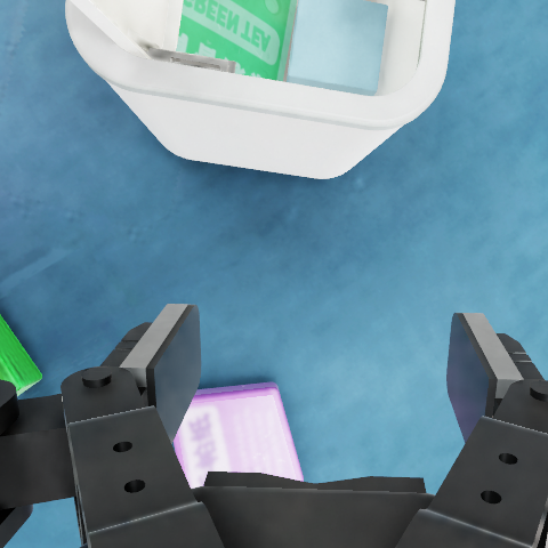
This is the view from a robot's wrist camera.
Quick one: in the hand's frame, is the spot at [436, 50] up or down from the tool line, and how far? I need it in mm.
Up by 72 mm.

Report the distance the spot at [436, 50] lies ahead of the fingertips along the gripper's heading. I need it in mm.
About 108 mm.

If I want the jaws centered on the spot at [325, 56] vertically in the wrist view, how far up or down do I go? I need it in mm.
Up by 72 mm.

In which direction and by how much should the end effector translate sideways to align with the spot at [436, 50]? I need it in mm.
Right by 40 mm.

